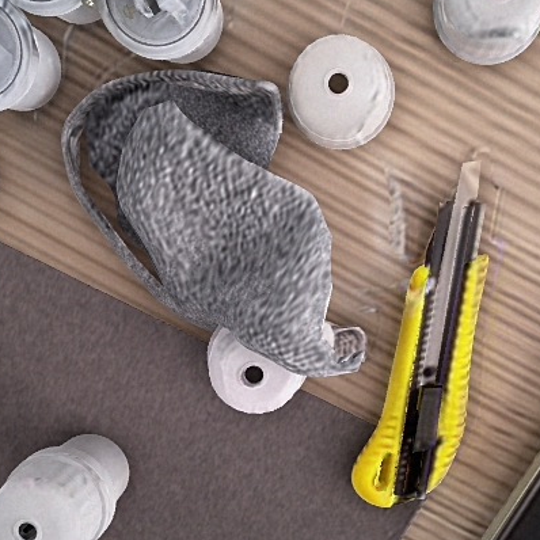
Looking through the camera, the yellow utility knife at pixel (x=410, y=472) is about 12.0 inches away.
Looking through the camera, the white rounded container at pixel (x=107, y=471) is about 12.4 inches away.
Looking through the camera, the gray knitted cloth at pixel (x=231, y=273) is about 11.2 inches away.
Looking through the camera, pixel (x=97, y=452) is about 12.6 inches away.
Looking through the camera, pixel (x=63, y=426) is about 13.5 inches away.
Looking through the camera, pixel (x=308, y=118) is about 11.1 inches away.
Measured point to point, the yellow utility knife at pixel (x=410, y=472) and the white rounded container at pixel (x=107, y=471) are 5.7 inches apart.
